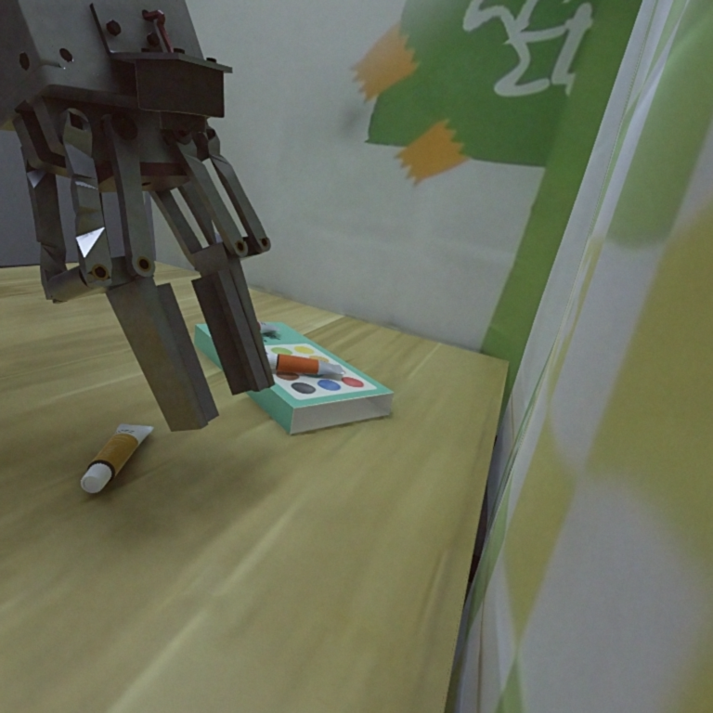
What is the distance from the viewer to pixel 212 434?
0.305 m

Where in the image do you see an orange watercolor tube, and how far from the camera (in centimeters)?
(289, 363), 36.1 centimeters

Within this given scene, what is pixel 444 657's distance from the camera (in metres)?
0.183

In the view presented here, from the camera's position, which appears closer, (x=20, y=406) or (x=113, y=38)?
(x=113, y=38)

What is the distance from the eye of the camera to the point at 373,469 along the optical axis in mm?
301

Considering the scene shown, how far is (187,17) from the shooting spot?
0.213 metres

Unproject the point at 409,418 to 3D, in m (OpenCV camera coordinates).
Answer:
(0.043, 0.050, 0.382)

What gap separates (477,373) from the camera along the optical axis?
523 millimetres

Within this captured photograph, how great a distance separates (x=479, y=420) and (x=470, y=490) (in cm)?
11.5

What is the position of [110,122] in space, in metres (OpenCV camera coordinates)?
(-0.093, -0.088, 0.178)

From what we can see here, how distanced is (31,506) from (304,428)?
0.162 metres

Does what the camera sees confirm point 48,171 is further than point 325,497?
No

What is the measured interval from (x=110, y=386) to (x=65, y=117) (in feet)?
0.718

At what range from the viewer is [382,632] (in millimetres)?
189

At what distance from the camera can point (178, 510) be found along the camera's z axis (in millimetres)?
233

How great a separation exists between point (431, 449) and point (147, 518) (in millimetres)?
191

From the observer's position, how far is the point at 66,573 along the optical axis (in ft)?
0.617

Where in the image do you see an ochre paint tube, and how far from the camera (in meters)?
(134, 434), 0.270 meters

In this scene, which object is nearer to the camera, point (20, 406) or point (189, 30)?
point (189, 30)
